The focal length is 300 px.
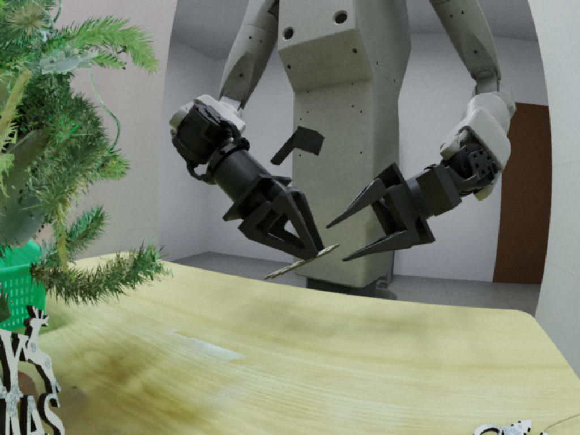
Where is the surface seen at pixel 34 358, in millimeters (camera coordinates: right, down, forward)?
(-117, 65, 92)

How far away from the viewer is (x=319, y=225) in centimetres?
58.4

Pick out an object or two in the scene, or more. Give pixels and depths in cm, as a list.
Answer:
- small green artificial tree [24,160]: 11.8 cm

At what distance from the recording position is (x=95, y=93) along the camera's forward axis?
0.15m

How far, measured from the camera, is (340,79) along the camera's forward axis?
0.53 meters

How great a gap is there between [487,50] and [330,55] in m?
0.41

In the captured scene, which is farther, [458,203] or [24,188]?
[458,203]

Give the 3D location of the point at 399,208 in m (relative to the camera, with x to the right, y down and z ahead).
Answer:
(0.122, -0.010, 0.321)

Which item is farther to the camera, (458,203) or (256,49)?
(256,49)

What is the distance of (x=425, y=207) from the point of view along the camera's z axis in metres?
0.33

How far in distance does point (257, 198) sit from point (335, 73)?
331mm

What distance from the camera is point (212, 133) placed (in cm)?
36.0

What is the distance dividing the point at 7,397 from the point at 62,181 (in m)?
0.10

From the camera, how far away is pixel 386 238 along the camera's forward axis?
348 mm

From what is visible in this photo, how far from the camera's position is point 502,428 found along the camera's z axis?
15.5 cm

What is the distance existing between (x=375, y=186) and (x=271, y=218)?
0.12 metres

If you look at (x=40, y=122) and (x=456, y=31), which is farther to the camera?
(x=456, y=31)
